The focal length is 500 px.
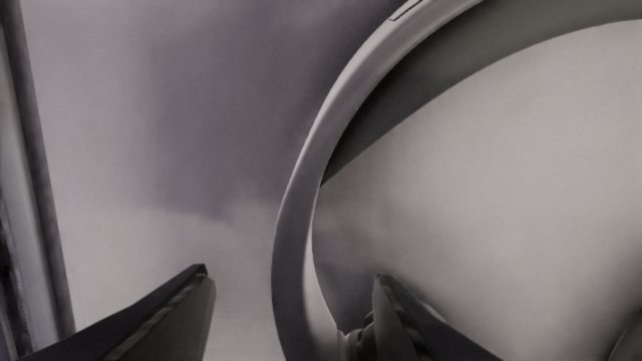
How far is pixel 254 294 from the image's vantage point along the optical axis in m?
0.185

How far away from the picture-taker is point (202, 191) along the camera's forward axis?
0.164 metres

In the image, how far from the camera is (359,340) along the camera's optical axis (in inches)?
6.60

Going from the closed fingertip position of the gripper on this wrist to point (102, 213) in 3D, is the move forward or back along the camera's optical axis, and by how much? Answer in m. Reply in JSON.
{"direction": "forward", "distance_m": 0.024}

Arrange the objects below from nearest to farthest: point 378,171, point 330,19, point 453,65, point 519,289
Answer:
point 453,65
point 330,19
point 378,171
point 519,289

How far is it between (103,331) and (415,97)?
0.079 metres

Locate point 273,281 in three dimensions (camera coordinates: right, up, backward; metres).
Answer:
(-0.012, -0.024, -0.121)

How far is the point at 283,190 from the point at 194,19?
0.193ft

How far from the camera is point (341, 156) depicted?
11.5cm

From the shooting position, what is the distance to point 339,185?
0.164 metres

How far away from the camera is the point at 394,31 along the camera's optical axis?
0.103 m

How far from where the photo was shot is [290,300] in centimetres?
12.2

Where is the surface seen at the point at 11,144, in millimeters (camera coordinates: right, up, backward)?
(-104, 12, -169)

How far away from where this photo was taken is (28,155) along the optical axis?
6.78 inches

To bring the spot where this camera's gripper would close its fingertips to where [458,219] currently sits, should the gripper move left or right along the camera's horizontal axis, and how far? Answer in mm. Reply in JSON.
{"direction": "right", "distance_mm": 55}

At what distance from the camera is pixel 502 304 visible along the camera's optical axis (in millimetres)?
189

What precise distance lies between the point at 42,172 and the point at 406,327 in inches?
5.82

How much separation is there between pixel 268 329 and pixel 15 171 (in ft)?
0.349

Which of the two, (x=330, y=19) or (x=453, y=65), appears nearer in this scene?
(x=453, y=65)

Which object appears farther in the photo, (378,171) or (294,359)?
(378,171)

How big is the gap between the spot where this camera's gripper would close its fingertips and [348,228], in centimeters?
3.4

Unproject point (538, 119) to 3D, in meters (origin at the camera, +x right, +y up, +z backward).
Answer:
(0.067, 0.019, -0.154)

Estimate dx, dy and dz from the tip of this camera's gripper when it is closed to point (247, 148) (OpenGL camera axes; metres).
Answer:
(-0.015, 0.035, -0.014)

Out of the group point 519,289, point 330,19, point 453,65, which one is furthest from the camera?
point 519,289

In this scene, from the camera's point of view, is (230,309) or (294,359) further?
(230,309)

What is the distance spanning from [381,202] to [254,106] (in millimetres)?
52

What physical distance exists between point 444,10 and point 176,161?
0.316ft
